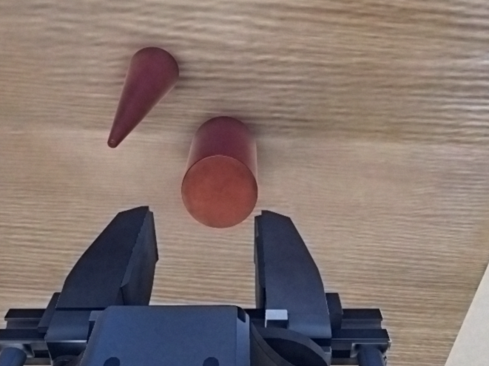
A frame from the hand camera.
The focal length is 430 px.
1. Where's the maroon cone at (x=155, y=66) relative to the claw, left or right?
Left.
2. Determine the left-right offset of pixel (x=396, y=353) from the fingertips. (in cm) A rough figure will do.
12cm to the right.
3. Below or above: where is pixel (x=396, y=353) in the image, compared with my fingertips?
Below.
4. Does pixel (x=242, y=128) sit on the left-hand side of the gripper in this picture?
No.
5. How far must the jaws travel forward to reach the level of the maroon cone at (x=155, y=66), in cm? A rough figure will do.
~7cm.
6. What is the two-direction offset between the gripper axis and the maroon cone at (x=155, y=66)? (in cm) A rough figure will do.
3cm to the left and 4cm up.
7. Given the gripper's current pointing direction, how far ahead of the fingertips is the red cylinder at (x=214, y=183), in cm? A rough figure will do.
~4cm.
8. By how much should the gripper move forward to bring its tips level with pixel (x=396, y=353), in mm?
~83mm.
